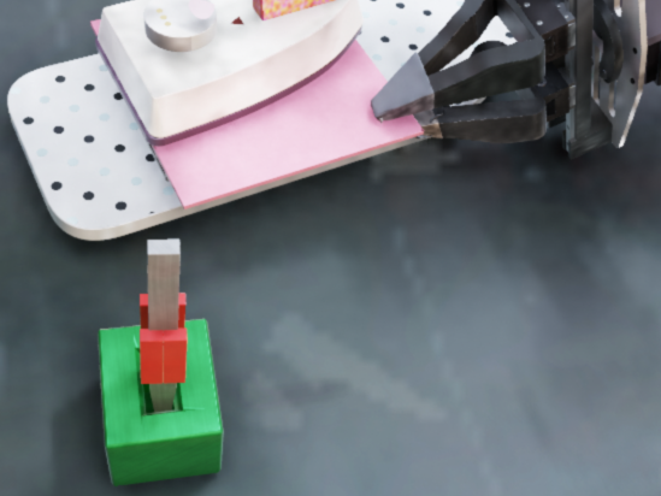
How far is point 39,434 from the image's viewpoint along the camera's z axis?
35.5 cm

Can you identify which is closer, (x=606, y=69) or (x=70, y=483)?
(x=70, y=483)

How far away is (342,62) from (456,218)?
0.098 meters

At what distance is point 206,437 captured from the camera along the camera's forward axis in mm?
324

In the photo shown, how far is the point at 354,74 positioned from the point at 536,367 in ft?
0.539

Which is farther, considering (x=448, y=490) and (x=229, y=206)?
(x=229, y=206)

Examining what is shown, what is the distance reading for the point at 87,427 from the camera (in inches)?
14.13

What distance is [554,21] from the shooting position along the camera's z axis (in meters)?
0.384

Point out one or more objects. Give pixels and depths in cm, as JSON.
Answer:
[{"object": "pink rectangular sheet", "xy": [336, 116], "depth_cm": 41.4}]

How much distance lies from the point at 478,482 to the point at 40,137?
0.256 m

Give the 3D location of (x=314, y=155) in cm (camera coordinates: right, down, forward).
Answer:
(-0.7, -4.2, 39.8)

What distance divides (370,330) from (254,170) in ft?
0.298

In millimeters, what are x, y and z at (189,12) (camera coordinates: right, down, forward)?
(-64, -107, 397)

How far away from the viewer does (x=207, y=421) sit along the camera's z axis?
326 mm

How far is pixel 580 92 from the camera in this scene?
16.86 inches

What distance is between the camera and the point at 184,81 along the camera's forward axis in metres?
0.382

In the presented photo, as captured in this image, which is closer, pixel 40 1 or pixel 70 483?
pixel 70 483

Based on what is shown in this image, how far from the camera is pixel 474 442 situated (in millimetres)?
378
